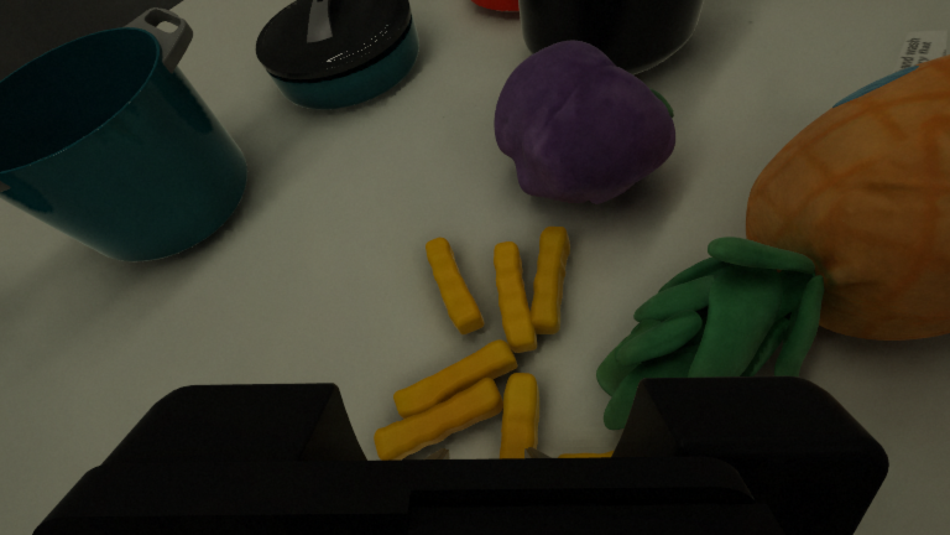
Q1. Suppose you drive the end effector forward by 0.16 m. Would you still come up short of the purple plush vegetable?
A1. no

Q2. From the tips of the fingers, how far is it to the yellow fry seen at (x=527, y=420)? Use m. Just the number.
A2. 0.023

Q3. State the up/down offset of the teal pot seen at (x=79, y=173) from the gripper's pointing line in the tool frame. Use m. Just the number. Positive means up.
A3. 0.071

Q4. Project the fingertip-to-teal pot seen at (x=79, y=173) vector onto the approach axis: how long is it? Use m. Just the number.
A4. 0.098

